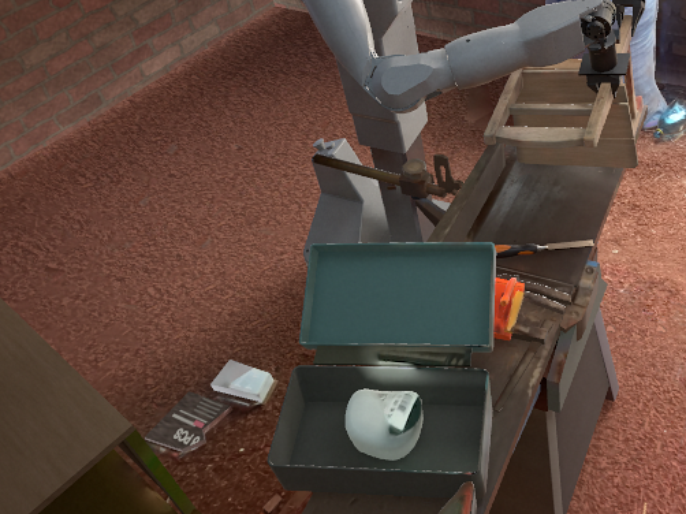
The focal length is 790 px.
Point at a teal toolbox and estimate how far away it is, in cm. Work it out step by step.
Pixel: (365, 308)
Edge pixels: (377, 494), (389, 243)
Apparent span = sqrt((389 - 377)**2 + (494 - 243)**2) = 251 px
True span ~ 52.2 cm
Depth = focal length * true span / apparent span = 790 * 52.2 / 251 = 164.3 cm
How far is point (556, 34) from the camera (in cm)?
158.4
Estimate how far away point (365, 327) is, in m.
1.656
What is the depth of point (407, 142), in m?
2.268
